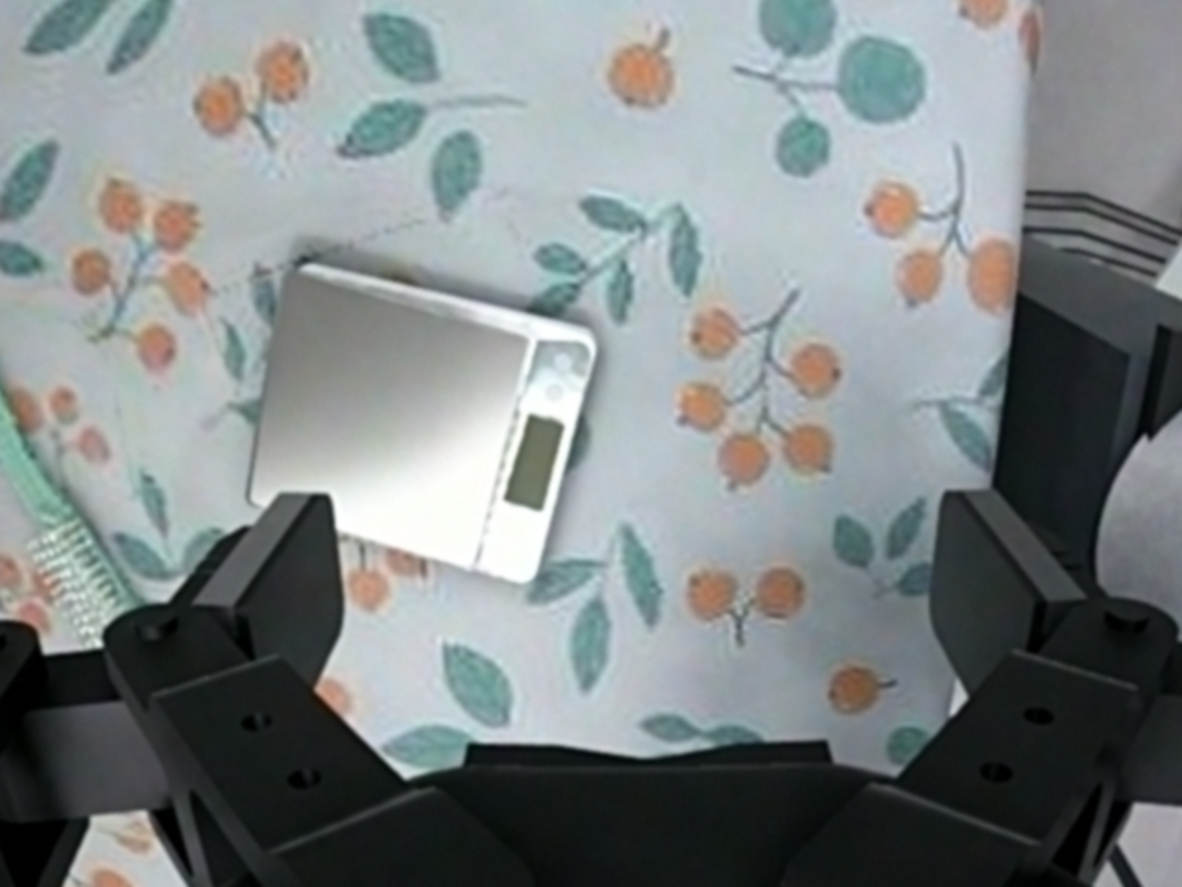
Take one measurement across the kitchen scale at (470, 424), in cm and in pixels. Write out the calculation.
Real span: about 12.1 cm
Edge pixels: (262, 383), (566, 460)
Span in the image = sqrt((566 - 262)^2 + (460 - 383)^2) = 314 px
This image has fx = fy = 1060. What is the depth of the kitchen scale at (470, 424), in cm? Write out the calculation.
Distance = focal length * real span / span in the image = 1060 * 12.1 / 314 = 40.8 cm
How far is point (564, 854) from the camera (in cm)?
7.2
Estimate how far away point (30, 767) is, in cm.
9.4
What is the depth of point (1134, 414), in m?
0.411
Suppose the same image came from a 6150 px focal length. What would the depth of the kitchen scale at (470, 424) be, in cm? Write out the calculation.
Distance = focal length * real span / span in the image = 6150 * 12.1 / 314 = 237.0 cm
